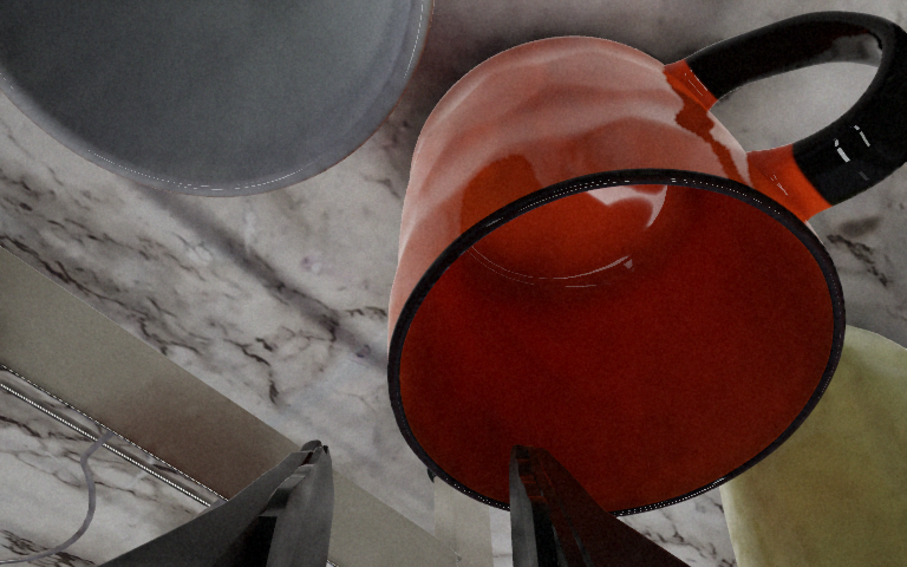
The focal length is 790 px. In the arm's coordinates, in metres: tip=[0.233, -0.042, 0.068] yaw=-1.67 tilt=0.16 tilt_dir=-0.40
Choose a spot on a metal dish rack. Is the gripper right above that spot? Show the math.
Metal dish rack: at (65, 363)
Going straight down, the gripper lands at: (430, 193)
Error right in the image: about -0.080 m
Error up in the image: about -0.011 m
Image right, in the arm's axes = (cos(yaw), sin(yaw)) = (cos(-1.67), sin(-1.67)) = (-0.099, -0.995)
Image up, in the arm's axes = (-sin(yaw), cos(yaw)) = (0.995, -0.099)
Move = error right * image right + error up * image up = -0.080 * (-0.099, -0.995) + (-0.011) * (0.995, -0.099) = (-0.003, 0.081) m
Target = tip + move = (0.233, -0.042) + (-0.003, 0.081) = (0.230, 0.039) m
Length of the move = sqrt((-0.003)^2 + 0.081^2) = 0.081 m
Lined up (within 0.02 m)? 0.081 >= 0.02, so no
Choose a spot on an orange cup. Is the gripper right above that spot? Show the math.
Orange cup: at (650, 375)
Going straight down, the gripper lands at: (430, 193)
Error right in the image: about 0.057 m
Error up in the image: about -0.035 m
Image right, in the arm's axes = (cos(yaw), sin(yaw)) = (cos(-1.67), sin(-1.67)) = (-0.099, -0.995)
Image up, in the arm's axes = (-sin(yaw), cos(yaw)) = (0.995, -0.099)
Move = error right * image right + error up * image up = 0.057 * (-0.099, -0.995) + (-0.035) * (0.995, -0.099) = (-0.040, -0.053) m
Target = tip + move = (0.233, -0.042) + (-0.040, -0.053) = (0.193, -0.095) m
Length of the move = sqrt((-0.040)^2 + (-0.053)^2) = 0.066 m
Lined up (within 0.02 m)? 0.066 >= 0.02, so no
